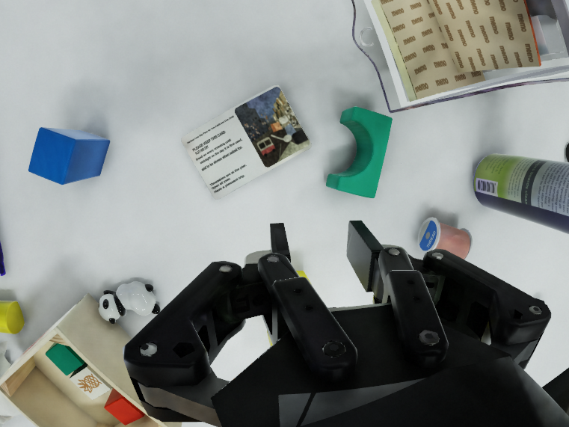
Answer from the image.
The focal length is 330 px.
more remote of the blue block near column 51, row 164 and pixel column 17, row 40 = pixel column 17, row 40
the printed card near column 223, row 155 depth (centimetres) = 23.6
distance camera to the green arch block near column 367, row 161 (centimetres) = 22.6
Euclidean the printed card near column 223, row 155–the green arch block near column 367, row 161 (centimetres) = 10.4
